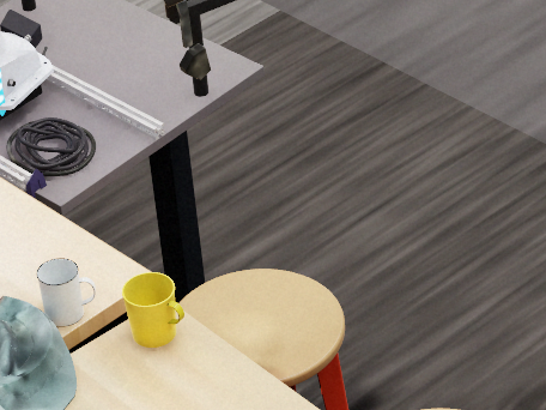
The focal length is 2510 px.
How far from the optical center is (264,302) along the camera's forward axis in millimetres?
4861

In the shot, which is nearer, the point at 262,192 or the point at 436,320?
the point at 436,320

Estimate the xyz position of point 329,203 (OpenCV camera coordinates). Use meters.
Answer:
(0.142, -0.004, 6.289)

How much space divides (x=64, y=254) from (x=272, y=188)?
6.177 feet

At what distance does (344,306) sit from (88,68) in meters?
1.097

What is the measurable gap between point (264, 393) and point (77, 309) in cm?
38.9

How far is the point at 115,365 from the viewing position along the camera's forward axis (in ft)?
14.014

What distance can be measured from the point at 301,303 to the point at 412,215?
1.410m

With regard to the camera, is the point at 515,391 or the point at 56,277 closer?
the point at 56,277

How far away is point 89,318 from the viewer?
437.4cm

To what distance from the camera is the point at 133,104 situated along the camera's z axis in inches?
198.82

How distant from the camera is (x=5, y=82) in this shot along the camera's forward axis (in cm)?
495.7

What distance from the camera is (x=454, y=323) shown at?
5.874 meters

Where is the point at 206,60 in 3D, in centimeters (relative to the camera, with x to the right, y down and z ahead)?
(-11.7, -25.4, 441.7)

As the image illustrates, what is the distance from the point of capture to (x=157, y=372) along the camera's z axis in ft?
13.939

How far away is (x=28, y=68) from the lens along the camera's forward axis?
5.009m

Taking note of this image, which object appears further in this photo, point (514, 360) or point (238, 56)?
point (514, 360)
